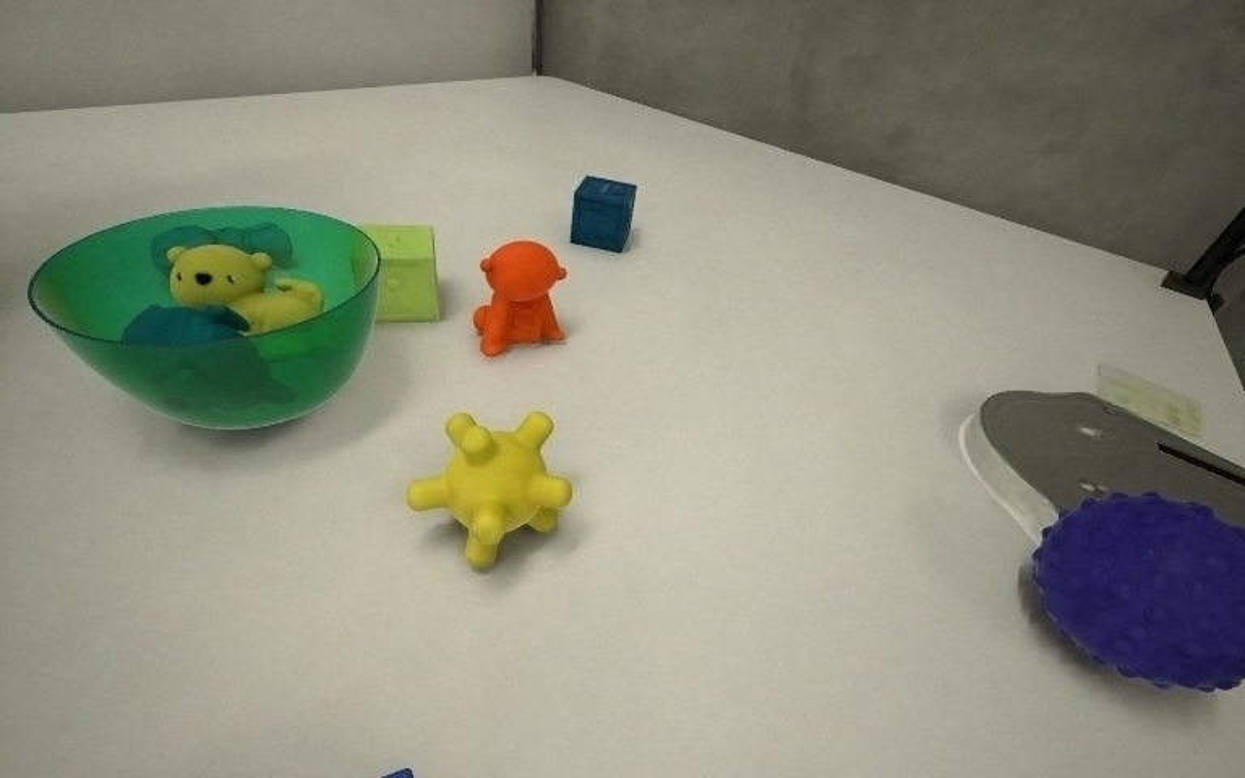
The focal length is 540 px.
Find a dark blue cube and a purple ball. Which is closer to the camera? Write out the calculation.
Dark blue cube: at (611, 209), depth ≈ 52.8 cm
Purple ball: at (1164, 629), depth ≈ 22.2 cm
Comparison: 22.2 < 52.8
Closer: purple ball
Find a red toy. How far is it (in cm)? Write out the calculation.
Location: (526, 312)
Endpoints: (517, 343), (523, 239)
Size in pixels = √((523 - 517)² + (343 - 239)²) = 104 px
Real size ≈ 7.6 cm
Distance = focal length · real size / size in pixels = 540 · 7.6 / 104 = 39.5 cm
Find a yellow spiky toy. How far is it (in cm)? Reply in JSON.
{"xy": [474, 488], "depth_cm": 24.0}
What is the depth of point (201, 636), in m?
0.222
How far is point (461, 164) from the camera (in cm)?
69.3
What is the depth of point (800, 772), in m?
0.214
